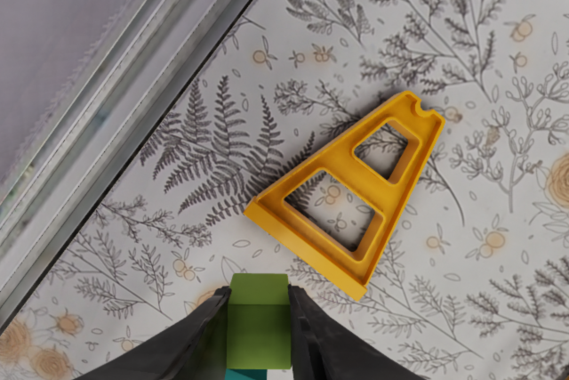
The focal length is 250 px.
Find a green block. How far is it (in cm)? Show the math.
Location: (268, 309)
Endpoints: (227, 321), (290, 321)
Span in pixels = 290 - 227 = 63 px
Actual span: about 2.4 cm
Depth = focal length * actual span / span in pixels = 250 * 2.4 / 63 = 9.5 cm
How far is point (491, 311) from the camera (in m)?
0.181
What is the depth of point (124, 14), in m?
0.217
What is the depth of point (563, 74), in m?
0.166
